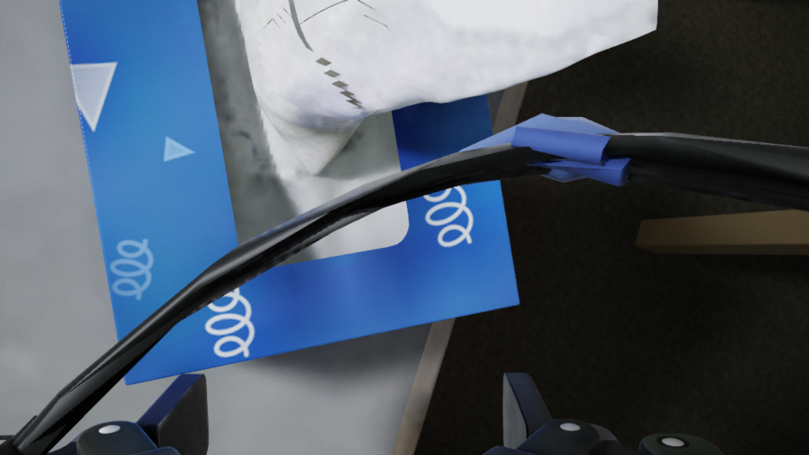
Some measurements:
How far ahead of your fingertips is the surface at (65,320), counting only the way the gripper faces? 8.1 centimetres.
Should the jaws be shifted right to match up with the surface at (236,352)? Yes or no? No.
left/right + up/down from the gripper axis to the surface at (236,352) Left: 3.5 centimetres, then up: 1.1 centimetres.
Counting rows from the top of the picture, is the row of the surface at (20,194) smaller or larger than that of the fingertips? Smaller.
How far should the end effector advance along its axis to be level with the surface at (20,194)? 8.3 centimetres.
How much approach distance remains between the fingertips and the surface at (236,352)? 0.8 centimetres.
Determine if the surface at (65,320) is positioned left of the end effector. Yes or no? Yes.
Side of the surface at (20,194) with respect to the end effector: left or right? Left.
